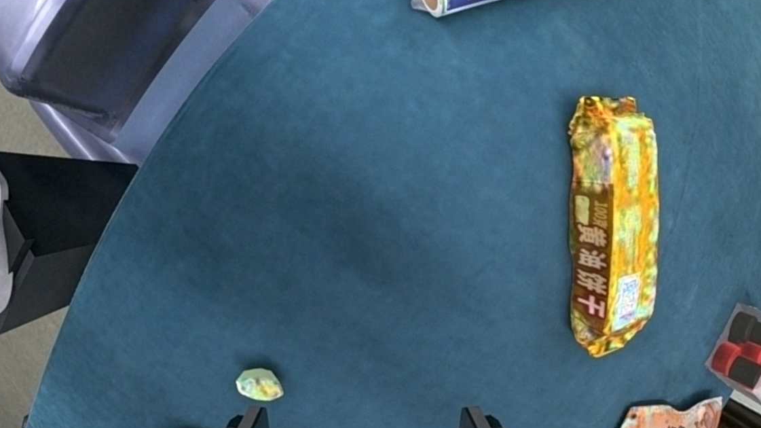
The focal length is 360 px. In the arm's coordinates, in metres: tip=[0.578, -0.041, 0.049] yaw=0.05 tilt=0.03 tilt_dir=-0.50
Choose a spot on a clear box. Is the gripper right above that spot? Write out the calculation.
Clear box: at (732, 339)
Where the gripper would land: (360, 340)
Error right in the picture ≈ 0.402 m
Error up in the picture ≈ -0.070 m
Picture right, in the arm's axes = (cos(yaw), sin(yaw)) = (cos(0.05), sin(0.05)) = (0.999, 0.050)
Picture up, in the arm's axes = (-sin(yaw), cos(yaw)) = (-0.050, 0.999)
Move = error right × picture right + error up × picture up = 0.402 × (0.999, 0.050) + (-0.070) × (-0.050, 0.999) = (0.405, -0.050) m
Goal = tip + move = (0.578, -0.041) + (0.405, -0.050) = (0.983, -0.091) m
Length of the move = √(0.405² + (-0.050)²) = 0.408 m
Lined up (within 0.02 m)? 0.408 ≥ 0.02, so no
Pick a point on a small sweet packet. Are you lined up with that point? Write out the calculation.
Small sweet packet: at (248, 384)
Where the gripper would land: (360, 340)
Error right in the picture ≈ -0.072 m
Error up in the picture ≈ -0.023 m
Picture right, in the arm's axes = (cos(yaw), sin(yaw)) = (cos(0.05), sin(0.05)) = (0.999, 0.050)
Picture up, in the arm's axes = (-sin(yaw), cos(yaw)) = (-0.050, 0.999)
Move = error right × picture right + error up × picture up = -0.072 × (0.999, 0.050) + (-0.023) × (-0.050, 0.999) = (-0.071, -0.027) m
Goal = tip + move = (0.578, -0.041) + (-0.071, -0.027) = (0.507, -0.068) m
Length of the move = √((-0.071)² + (-0.027)²) = 0.076 m
Lined up (within 0.02 m)? 0.076 ≥ 0.02, so no
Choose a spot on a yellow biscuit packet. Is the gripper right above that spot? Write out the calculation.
Yellow biscuit packet: at (618, 305)
Where the gripper would land: (360, 340)
Error right in the picture ≈ 0.171 m
Error up in the picture ≈ 0.023 m
Picture right, in the arm's axes = (cos(yaw), sin(yaw)) = (cos(0.05), sin(0.05)) = (0.999, 0.050)
Picture up, in the arm's axes = (-sin(yaw), cos(yaw)) = (-0.050, 0.999)
Move = error right × picture right + error up × picture up = 0.171 × (0.999, 0.050) + 0.023 × (-0.050, 0.999) = (0.170, 0.032) m
Goal = tip + move = (0.578, -0.041) + (0.170, 0.032) = (0.748, -0.009) m
Length of the move = √(0.170² + 0.032²) = 0.173 m
Lined up (within 0.02 m)? 0.173 ≥ 0.02, so no
